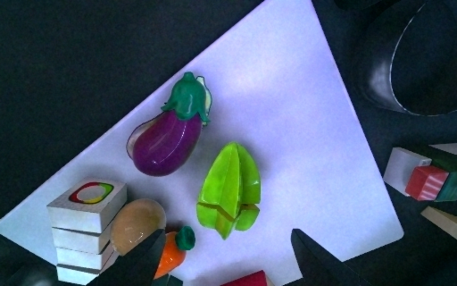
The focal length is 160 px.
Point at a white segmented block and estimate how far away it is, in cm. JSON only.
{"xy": [78, 214], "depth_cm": 11.9}
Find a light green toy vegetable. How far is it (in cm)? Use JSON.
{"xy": [214, 218], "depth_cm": 12.6}
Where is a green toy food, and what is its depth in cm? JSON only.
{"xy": [230, 168], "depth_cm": 11.6}
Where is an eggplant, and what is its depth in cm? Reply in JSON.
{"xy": [174, 136], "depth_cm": 10.3}
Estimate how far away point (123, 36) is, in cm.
11.6
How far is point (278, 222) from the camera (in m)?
0.17
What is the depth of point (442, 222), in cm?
16.3
